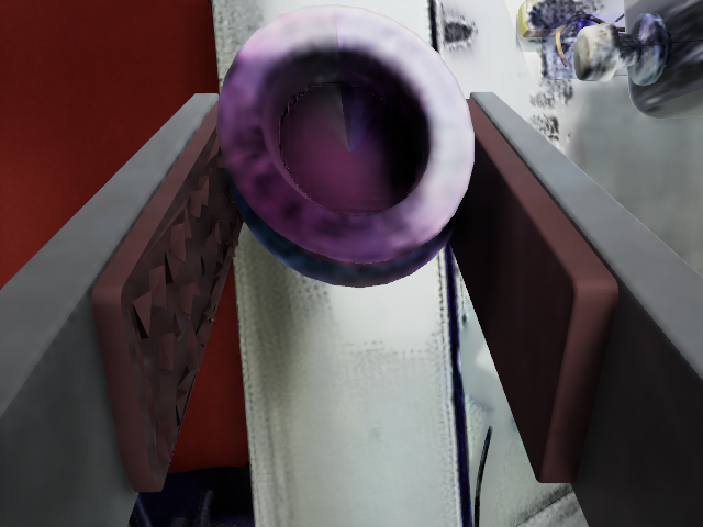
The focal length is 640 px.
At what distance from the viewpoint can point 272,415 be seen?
30.9 cm

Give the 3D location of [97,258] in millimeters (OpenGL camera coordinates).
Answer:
(-18, 0, -46)

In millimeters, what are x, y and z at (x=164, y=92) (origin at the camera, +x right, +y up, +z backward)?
(-207, 189, -703)

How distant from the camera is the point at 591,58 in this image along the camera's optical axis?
20.1 cm

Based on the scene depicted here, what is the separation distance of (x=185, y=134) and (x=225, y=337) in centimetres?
66.0

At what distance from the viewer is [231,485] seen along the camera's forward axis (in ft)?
2.168

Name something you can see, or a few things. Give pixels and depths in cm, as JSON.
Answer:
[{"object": "purple-topped thread cone", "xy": [356, 160], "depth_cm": 6.9}, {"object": "sewing machine tension knob", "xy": [594, 52], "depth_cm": 20.0}]

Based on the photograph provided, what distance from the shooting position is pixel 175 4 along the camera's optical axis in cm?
70.0

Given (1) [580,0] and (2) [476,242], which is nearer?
(2) [476,242]

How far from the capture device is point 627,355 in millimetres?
43

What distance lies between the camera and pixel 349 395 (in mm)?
310

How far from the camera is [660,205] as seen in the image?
1.017 ft

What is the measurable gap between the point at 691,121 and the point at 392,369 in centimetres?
18.9

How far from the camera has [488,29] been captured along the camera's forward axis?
30.5cm

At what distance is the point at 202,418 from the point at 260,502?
1.403 feet

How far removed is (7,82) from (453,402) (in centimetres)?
63.5

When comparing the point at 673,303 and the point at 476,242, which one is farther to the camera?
the point at 476,242

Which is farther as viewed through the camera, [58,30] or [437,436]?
[58,30]
